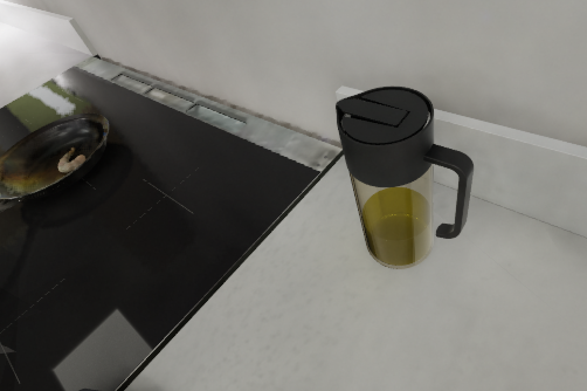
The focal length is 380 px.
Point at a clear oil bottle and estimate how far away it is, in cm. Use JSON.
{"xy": [393, 227], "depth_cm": 34.9}
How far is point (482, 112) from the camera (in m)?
0.382
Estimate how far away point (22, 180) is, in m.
0.675
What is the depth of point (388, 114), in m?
0.300
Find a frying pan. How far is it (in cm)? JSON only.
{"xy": [18, 171], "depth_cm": 68.6}
